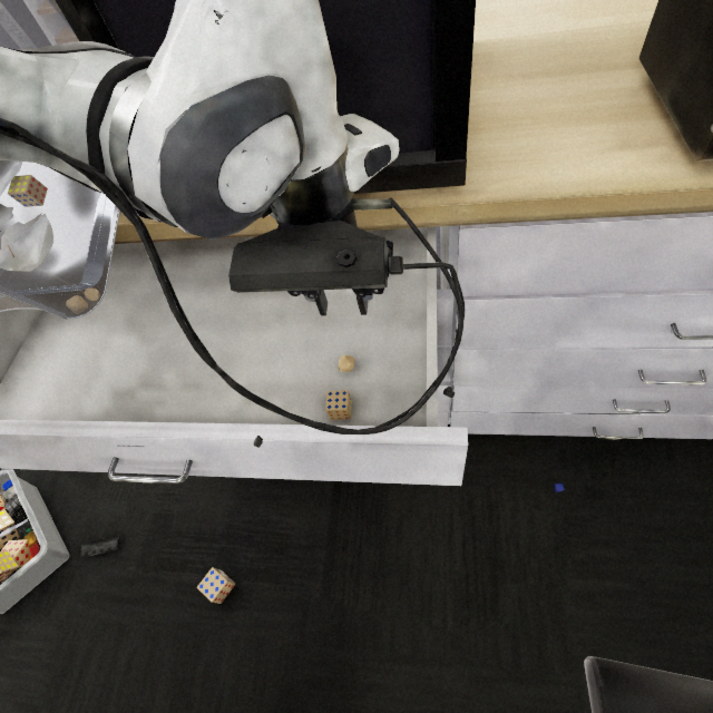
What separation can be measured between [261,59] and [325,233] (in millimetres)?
138

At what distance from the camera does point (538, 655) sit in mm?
991

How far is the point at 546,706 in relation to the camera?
944mm

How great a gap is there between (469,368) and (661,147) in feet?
1.484

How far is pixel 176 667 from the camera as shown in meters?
1.081

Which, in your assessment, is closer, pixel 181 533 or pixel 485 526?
pixel 485 526

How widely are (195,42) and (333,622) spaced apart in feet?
3.812

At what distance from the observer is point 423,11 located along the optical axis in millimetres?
433

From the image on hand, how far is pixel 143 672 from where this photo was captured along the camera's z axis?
1086 mm

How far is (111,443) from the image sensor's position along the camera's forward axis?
52.5 cm

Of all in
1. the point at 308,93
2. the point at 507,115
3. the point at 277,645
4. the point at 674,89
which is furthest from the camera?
the point at 277,645

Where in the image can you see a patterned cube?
(220, 583)

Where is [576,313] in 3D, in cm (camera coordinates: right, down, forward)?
(34.7, -6.8, 71.3)

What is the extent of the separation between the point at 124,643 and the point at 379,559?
2.187 feet

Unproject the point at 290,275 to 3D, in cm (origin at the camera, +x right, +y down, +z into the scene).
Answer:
(-5.4, -6.6, 37.0)

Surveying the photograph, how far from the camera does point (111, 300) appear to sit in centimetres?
78.3

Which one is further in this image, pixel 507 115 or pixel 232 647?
pixel 232 647

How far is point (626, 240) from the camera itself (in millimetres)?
588
